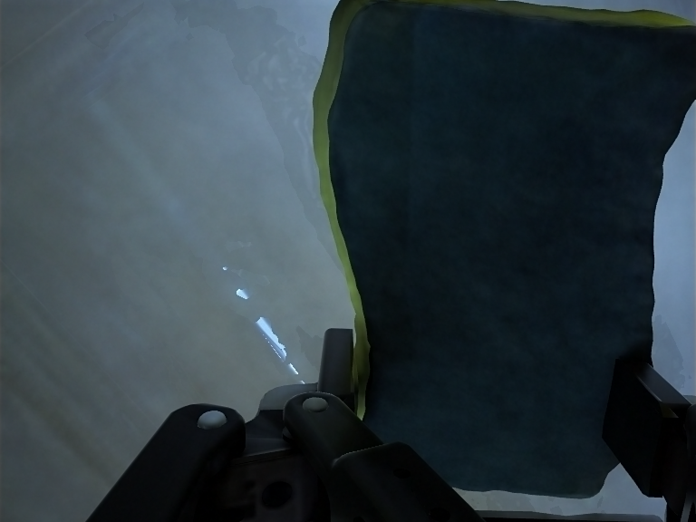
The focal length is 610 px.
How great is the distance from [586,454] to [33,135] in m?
0.282

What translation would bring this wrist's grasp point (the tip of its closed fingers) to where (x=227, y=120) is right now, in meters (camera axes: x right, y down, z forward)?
(-0.090, -0.095, 0.134)

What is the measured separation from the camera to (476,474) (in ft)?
0.509

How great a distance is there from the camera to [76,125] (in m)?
0.299

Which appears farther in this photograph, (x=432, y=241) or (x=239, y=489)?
(x=432, y=241)

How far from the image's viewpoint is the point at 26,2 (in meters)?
0.225

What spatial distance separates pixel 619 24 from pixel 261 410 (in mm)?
100

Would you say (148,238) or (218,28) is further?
(148,238)

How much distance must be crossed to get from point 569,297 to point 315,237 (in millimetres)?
201

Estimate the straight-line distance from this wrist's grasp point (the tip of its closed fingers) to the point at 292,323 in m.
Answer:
0.191

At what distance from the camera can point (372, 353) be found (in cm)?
14.2

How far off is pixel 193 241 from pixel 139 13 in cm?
11.3

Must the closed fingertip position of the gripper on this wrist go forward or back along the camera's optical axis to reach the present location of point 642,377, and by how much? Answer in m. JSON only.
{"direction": "back", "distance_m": 0.031}

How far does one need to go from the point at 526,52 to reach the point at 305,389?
0.259ft

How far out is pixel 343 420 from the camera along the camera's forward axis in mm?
108

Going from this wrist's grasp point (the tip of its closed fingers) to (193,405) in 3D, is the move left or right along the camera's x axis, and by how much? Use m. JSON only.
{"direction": "left", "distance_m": 0.059}

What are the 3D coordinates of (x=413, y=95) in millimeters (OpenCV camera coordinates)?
(12, -31, 116)

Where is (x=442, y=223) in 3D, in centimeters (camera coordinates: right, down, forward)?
(2.0, -0.8, 12.7)

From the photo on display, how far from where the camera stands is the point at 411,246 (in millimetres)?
130

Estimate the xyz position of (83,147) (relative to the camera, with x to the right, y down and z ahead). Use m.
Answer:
(-0.131, -0.056, 0.304)

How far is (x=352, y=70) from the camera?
4.49 inches

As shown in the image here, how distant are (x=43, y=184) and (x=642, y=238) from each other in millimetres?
285

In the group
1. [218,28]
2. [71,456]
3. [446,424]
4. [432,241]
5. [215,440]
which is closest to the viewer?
[215,440]

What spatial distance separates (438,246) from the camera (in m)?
0.130

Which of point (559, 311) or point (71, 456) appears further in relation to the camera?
point (71, 456)

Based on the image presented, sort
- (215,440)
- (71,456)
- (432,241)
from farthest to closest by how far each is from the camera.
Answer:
(71,456) → (432,241) → (215,440)

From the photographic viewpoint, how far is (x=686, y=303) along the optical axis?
0.341 metres
